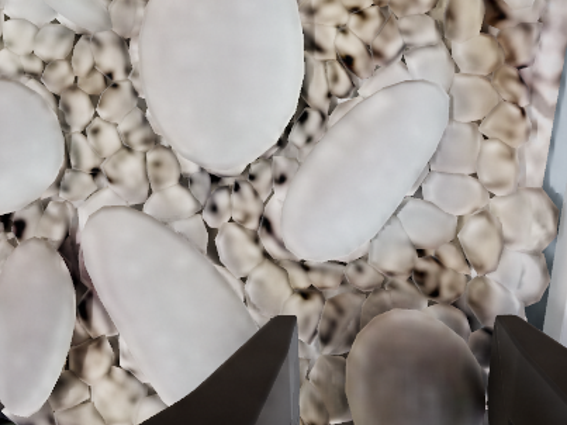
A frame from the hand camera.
The single white pebble at x=342, y=173 is roughly 1.5 cm across.
The object referred to as the single white pebble at x=342, y=173 is roughly 3.0 cm long.
